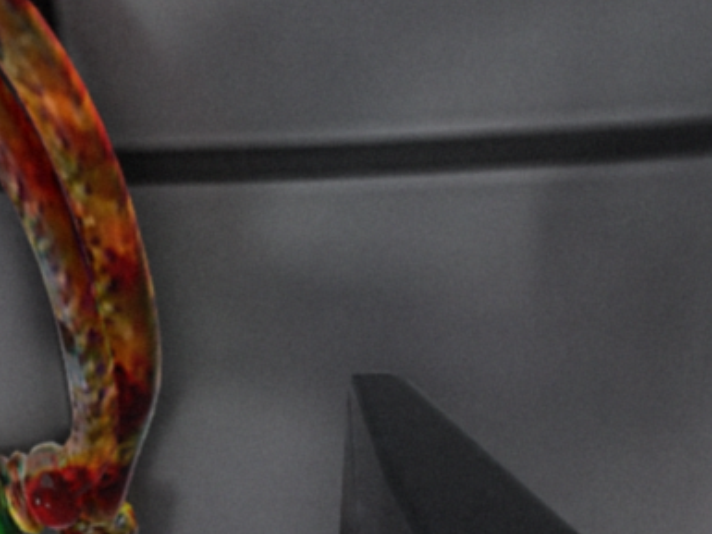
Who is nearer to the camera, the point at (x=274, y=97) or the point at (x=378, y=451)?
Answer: the point at (x=378, y=451)
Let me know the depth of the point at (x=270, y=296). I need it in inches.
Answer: 3.8 inches
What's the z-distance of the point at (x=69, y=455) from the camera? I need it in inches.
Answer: 3.9 inches
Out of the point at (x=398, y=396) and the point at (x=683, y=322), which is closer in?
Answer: the point at (x=398, y=396)
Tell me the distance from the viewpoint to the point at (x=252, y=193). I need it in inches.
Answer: 3.6 inches
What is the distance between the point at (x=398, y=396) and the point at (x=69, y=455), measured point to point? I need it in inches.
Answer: 1.3 inches
